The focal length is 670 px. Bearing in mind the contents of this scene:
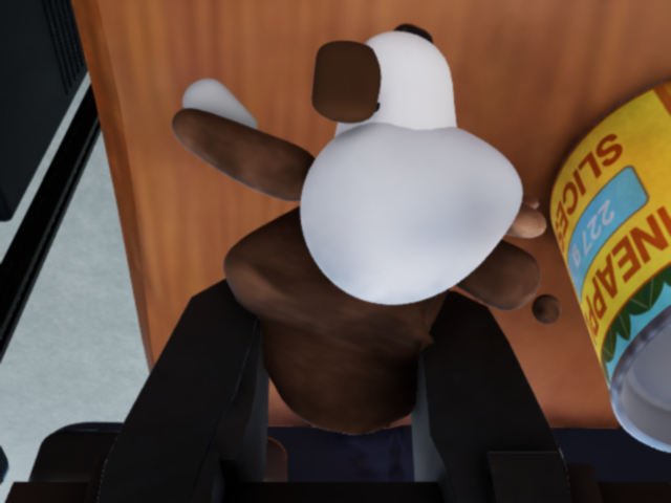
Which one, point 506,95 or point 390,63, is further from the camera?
point 506,95

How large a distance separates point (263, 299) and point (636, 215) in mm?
77

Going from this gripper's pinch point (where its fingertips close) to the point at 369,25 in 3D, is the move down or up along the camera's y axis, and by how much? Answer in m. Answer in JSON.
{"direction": "up", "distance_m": 0.061}

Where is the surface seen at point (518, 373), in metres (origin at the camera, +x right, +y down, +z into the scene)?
(0.030, 0.020, 0.111)

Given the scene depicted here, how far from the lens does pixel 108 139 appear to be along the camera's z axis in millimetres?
161

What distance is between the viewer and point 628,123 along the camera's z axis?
14.7 cm

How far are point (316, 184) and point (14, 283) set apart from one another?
0.439 meters

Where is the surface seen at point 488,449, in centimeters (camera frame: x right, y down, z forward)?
(2.3, 2.9, 10.0)

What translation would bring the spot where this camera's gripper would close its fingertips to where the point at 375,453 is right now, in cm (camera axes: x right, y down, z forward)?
(1.4, 5.8, 10.7)

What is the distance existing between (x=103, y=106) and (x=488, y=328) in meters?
0.100

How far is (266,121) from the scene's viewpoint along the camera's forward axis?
15.6cm

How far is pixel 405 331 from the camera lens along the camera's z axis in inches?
4.42

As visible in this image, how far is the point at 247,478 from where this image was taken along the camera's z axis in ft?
0.348

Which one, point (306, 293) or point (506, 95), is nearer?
point (306, 293)

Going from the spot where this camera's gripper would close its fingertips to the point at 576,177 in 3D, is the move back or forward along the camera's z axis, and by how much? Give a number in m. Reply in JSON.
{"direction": "forward", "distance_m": 0.023}

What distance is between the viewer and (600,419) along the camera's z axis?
0.808 feet

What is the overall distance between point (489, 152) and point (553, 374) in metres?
0.158

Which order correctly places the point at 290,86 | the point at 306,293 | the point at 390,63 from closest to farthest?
the point at 390,63, the point at 306,293, the point at 290,86

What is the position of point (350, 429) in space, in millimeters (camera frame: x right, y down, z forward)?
(3, 32, 120)

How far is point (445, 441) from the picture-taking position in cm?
10.1

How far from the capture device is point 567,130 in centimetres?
15.9

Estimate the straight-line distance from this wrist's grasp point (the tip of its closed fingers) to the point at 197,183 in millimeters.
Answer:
59

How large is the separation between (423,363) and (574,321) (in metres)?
0.111

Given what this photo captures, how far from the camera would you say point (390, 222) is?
0.256 ft

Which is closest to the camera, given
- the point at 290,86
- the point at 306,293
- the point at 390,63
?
the point at 390,63

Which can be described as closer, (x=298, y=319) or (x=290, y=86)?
(x=298, y=319)

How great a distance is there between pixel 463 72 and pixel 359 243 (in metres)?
0.083
